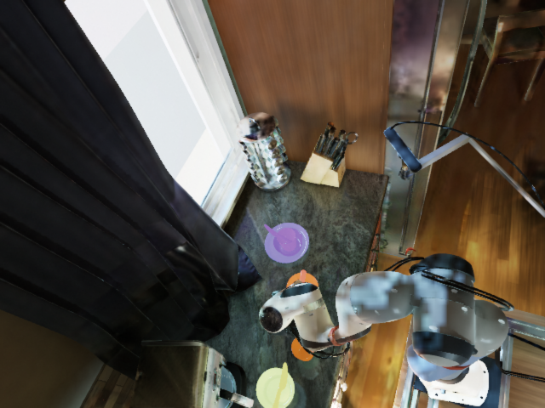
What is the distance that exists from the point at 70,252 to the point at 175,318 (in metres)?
0.522

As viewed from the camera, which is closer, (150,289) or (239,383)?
(150,289)

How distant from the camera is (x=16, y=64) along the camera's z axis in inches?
26.98

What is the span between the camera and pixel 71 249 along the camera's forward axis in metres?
0.889

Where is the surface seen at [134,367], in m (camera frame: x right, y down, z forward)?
(-0.430, 0.509, 1.170)

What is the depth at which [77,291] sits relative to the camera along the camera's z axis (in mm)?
913

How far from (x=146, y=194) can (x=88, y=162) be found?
26.2 centimetres

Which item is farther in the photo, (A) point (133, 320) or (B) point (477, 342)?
(A) point (133, 320)

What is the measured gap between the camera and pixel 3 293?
73.8 centimetres

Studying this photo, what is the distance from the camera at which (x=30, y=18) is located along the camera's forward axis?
2.226ft

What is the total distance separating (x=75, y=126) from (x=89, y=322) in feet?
1.602

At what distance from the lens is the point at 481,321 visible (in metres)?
0.737

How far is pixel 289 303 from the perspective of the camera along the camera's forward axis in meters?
1.006

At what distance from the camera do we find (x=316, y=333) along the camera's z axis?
3.256 ft

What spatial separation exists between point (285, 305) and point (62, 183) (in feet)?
1.999

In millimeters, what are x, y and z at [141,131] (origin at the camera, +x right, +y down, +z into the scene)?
(-347, -193, 1001)
